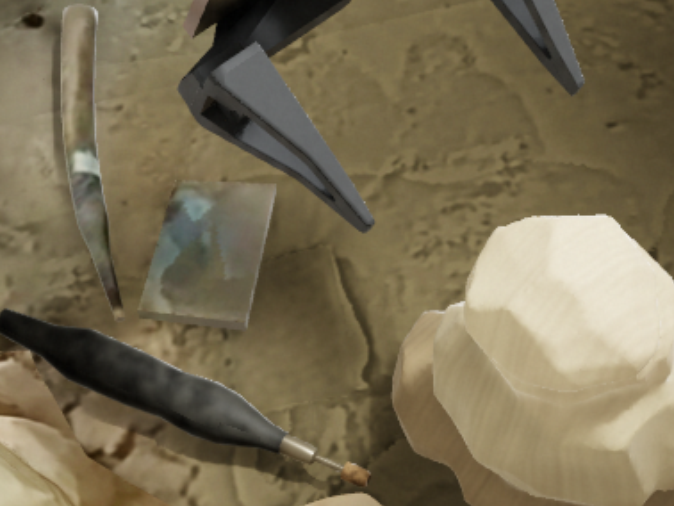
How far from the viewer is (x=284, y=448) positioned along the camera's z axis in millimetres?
1686

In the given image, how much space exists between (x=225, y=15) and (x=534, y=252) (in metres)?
0.145

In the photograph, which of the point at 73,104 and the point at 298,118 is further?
the point at 73,104

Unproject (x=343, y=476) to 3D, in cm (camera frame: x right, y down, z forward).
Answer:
(0.2, 8.5, 168.1)

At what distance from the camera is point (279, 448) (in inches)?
66.39

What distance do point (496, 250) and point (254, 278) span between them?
196mm

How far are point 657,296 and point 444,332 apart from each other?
9.8 centimetres

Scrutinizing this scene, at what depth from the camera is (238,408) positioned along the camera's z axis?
168.8 centimetres

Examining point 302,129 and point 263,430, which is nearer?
point 302,129

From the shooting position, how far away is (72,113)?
176.4 centimetres

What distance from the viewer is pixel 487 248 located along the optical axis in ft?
5.120

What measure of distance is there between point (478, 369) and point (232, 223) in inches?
7.28

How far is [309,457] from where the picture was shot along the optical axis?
168.4 centimetres

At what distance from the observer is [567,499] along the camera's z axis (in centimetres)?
161.7

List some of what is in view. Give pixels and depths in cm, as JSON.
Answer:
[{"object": "carving knife", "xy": [90, 204], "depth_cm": 174.4}, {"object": "small rectangular block", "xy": [221, 285], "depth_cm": 173.0}]

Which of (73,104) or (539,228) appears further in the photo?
(73,104)

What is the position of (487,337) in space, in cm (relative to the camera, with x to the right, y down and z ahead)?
(5.3, 3.0, 155.4)

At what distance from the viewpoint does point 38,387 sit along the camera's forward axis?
1.693m
